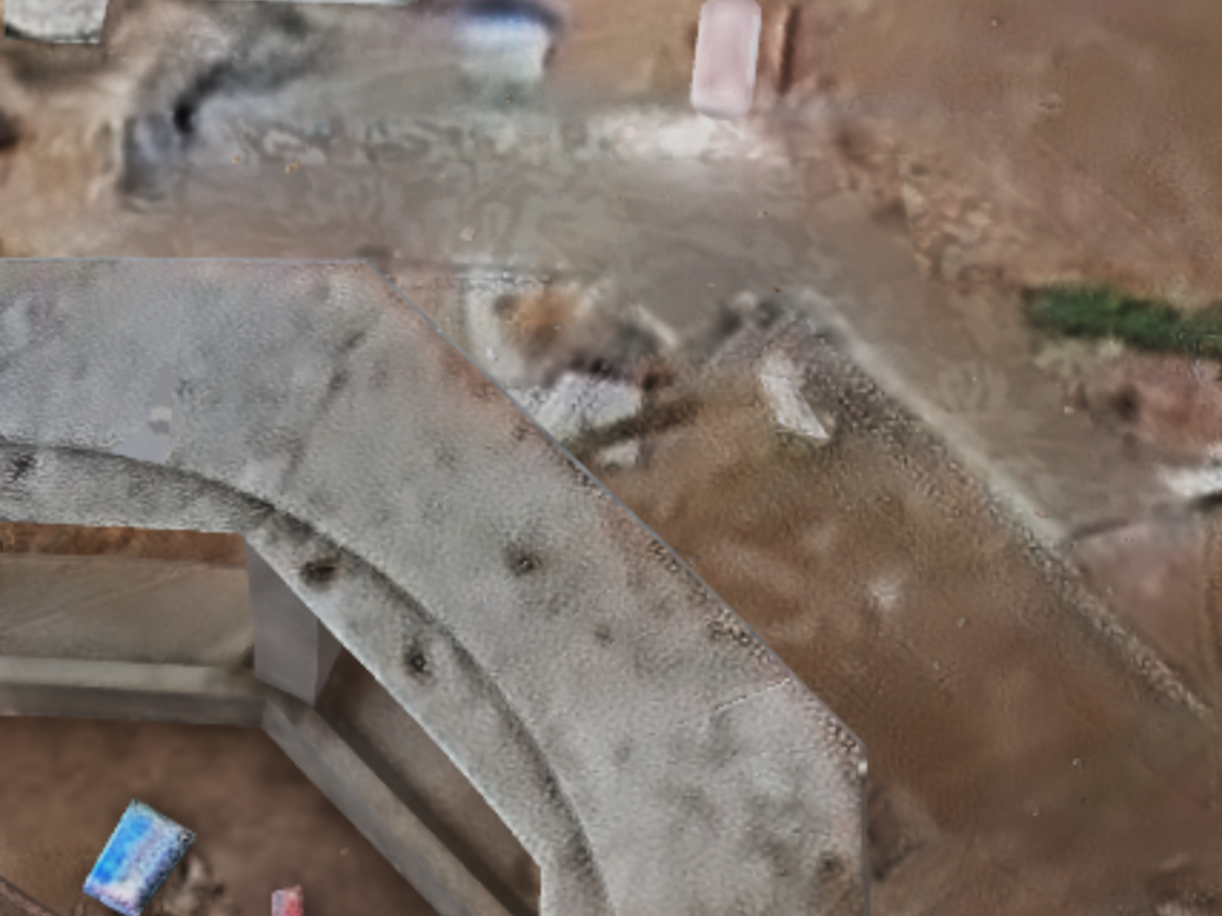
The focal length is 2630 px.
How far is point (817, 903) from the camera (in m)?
0.592
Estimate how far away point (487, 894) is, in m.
0.915
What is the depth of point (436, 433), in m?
0.638
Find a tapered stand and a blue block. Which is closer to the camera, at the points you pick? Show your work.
Tapered stand: pixel (530, 682), depth: about 61.2 cm
Blue block: pixel (130, 845), depth: about 93.1 cm
Comparison: 61.2 < 93.1
Closer to the camera: tapered stand
